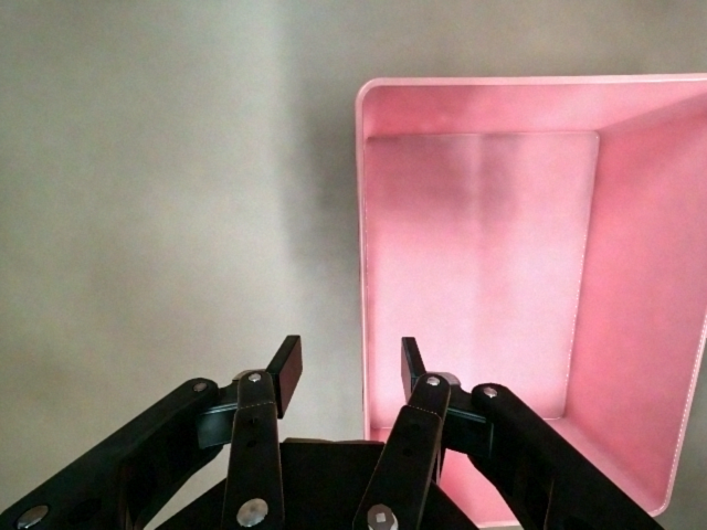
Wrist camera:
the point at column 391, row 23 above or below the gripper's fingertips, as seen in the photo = above
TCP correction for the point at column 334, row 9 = left 2.3cm; up 23.3cm
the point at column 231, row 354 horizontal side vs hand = left
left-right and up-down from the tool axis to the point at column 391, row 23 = right 2.5cm; up 22.4cm
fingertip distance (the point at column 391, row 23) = 26.6cm
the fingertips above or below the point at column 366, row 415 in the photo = above
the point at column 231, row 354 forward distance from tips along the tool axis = 12.4cm
